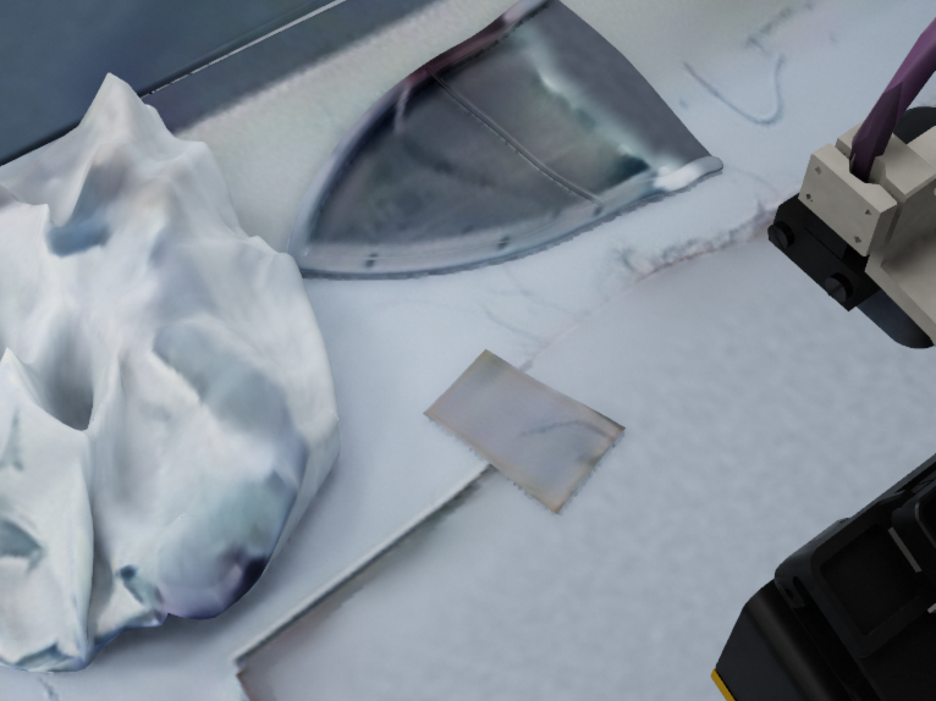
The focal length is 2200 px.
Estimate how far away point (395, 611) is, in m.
0.90
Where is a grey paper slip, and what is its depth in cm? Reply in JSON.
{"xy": [533, 441], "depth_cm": 95.5}
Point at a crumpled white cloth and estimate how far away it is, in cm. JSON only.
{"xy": [104, 320], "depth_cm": 93.2}
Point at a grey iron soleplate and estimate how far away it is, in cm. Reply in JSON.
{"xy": [534, 88], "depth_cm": 109.6}
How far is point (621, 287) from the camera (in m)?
1.01
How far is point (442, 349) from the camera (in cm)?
99.1
